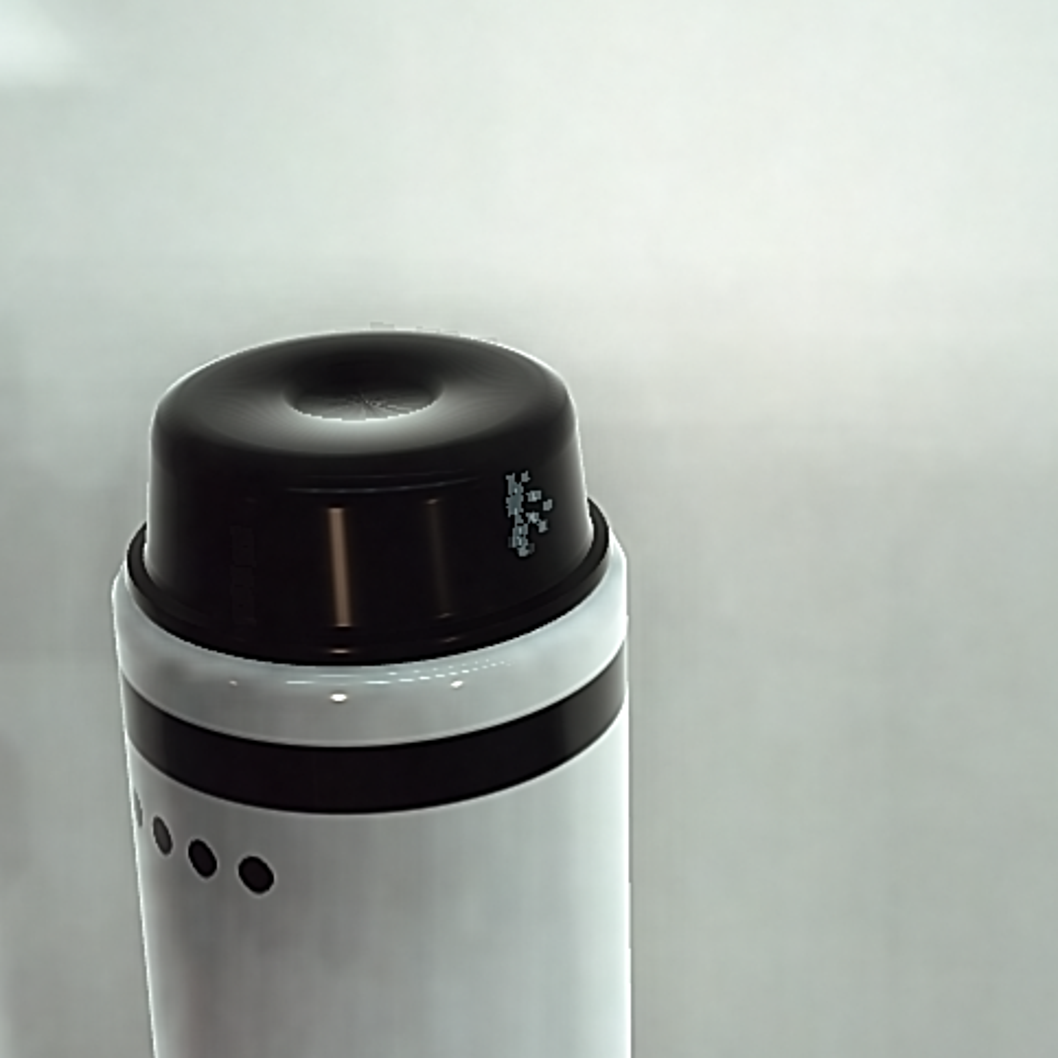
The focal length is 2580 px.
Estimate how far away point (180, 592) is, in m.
0.074
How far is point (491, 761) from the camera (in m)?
0.074
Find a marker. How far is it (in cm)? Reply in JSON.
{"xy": [303, 739], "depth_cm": 7.2}
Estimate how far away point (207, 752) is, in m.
0.073
